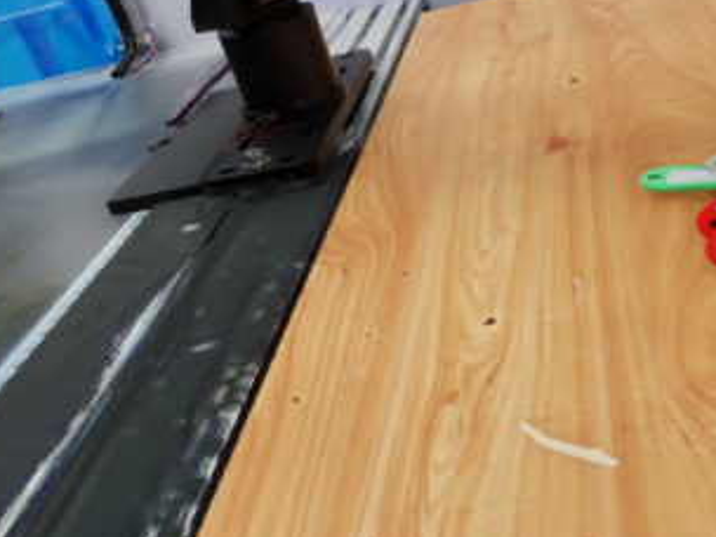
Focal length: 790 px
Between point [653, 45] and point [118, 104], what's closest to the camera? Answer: Point [653, 45], it seems.
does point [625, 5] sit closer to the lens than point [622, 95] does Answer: nope
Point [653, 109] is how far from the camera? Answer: It's about 395 millimeters away.
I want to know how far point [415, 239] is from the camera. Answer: Roughly 356 millimeters.
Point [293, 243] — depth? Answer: 384 millimeters or so.
